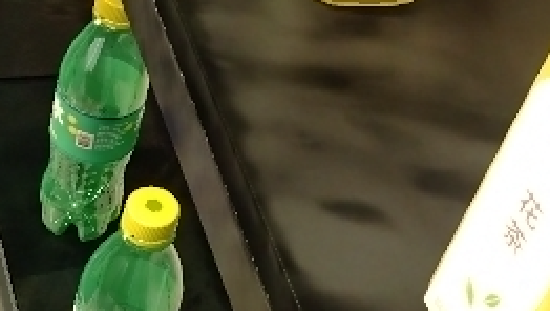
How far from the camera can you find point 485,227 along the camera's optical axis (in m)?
0.392

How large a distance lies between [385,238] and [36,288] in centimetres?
52.1

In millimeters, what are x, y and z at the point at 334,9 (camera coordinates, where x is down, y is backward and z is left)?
(-64, -546, -26)

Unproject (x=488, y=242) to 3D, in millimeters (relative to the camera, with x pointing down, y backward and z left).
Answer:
(28, -392, -68)

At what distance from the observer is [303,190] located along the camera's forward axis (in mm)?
468

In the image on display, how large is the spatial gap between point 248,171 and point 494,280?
11.6cm

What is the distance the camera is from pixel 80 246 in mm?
967

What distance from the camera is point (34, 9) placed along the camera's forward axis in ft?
3.715

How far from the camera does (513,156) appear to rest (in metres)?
0.373

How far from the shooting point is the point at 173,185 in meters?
1.029

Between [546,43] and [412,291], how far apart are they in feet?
0.572

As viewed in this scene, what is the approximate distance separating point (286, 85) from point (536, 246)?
0.543 ft

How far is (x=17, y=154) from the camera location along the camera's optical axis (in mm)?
1014

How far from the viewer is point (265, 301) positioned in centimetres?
43.0

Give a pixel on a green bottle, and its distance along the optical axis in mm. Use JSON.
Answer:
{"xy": [143, 257], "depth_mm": 717}
